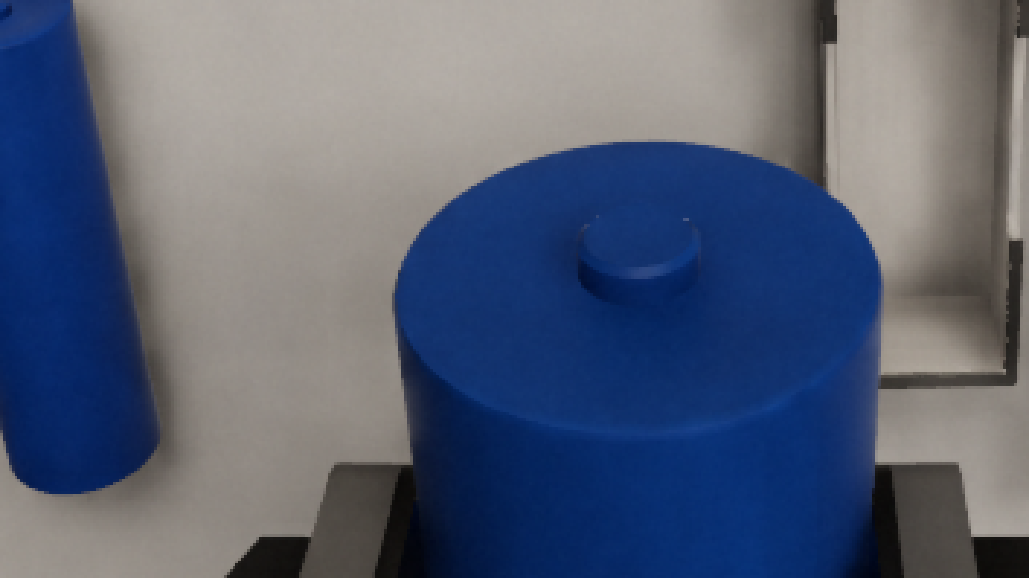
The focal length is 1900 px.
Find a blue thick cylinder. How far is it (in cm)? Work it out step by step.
Position in the image: (565, 498)
Edges: (413, 471), (874, 471)
Span in the image = 874 − 413 = 461 px
Physical span ≈ 3.1 cm
Depth = focal length × physical span ÷ span in the image = 1900 × 3.1 ÷ 461 = 12.8 cm
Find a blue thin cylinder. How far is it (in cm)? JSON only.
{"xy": [24, 172], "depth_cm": 16.8}
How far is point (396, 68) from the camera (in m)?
0.179
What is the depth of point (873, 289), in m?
0.127
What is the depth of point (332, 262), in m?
0.190
